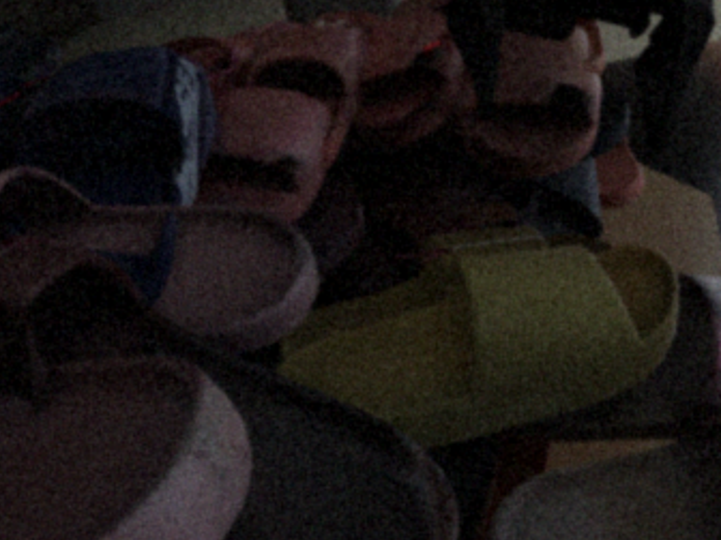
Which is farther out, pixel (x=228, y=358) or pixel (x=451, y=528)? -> It's pixel (x=228, y=358).
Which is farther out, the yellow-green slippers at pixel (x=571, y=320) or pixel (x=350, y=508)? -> It's the yellow-green slippers at pixel (x=571, y=320).
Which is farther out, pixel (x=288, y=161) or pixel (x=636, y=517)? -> It's pixel (x=288, y=161).
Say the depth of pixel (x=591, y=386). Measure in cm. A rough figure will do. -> Pixel (x=591, y=386) sits about 28 cm away.
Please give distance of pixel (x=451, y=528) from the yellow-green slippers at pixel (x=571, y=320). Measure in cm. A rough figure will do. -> Looks like 13 cm.
